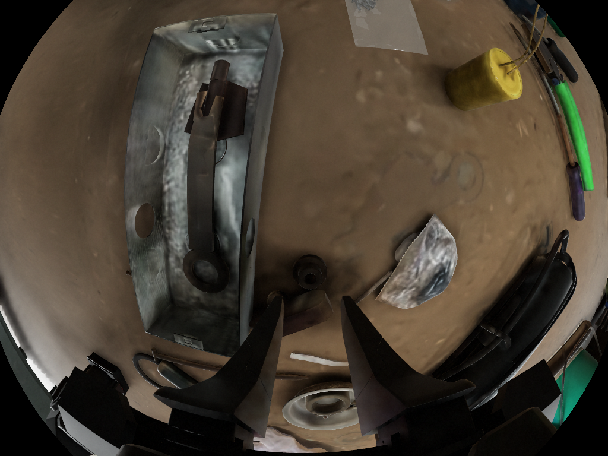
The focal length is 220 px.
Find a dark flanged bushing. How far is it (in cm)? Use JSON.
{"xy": [308, 260], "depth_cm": 15.4}
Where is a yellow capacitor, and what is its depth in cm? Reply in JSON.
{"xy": [487, 86], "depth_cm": 8.6}
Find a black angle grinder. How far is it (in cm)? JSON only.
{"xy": [526, 322], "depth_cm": 12.9}
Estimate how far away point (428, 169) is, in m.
0.144
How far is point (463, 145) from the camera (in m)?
0.138
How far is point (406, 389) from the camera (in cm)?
5.2
